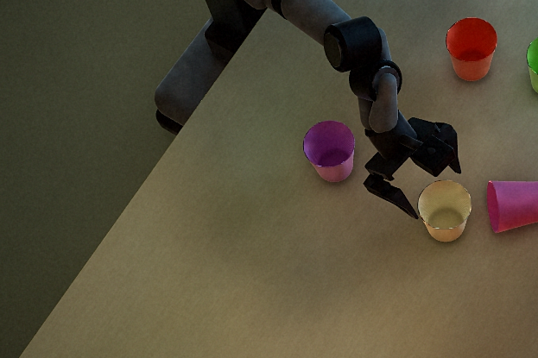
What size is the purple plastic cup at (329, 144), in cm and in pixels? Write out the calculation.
Physical size: about 9.5 cm
Edges: (329, 120), (329, 180)
Size in the image = 180 - 120 = 60 px
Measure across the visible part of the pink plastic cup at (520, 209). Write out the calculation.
Physical size: about 6.7 cm
Edges: (520, 181), (520, 226)
Size in the image = 226 - 181 = 45 px
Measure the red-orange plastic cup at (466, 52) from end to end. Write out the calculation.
Physical size: about 9.7 cm
Edges: (459, 77), (478, 18)
Size in the image = sqrt((478 - 459)^2 + (77 - 18)^2) = 62 px
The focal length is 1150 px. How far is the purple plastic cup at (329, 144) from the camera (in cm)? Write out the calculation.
Depth = focal length * physical size / size in the image = 1150 * 9.5 / 60 = 182.1 cm
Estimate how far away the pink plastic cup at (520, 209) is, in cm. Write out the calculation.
Depth = focal length * physical size / size in the image = 1150 * 6.7 / 45 = 171.2 cm
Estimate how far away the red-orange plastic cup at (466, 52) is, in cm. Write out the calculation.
Depth = focal length * physical size / size in the image = 1150 * 9.7 / 62 = 179.9 cm
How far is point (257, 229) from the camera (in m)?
1.762
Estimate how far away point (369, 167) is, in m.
1.602
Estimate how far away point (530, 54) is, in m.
1.734
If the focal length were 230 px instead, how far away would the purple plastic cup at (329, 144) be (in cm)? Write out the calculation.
Depth = focal length * physical size / size in the image = 230 * 9.5 / 60 = 36.4 cm
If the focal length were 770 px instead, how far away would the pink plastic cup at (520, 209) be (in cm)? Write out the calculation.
Depth = focal length * physical size / size in the image = 770 * 6.7 / 45 = 114.6 cm
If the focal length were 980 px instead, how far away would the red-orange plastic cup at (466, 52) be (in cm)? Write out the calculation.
Depth = focal length * physical size / size in the image = 980 * 9.7 / 62 = 153.3 cm
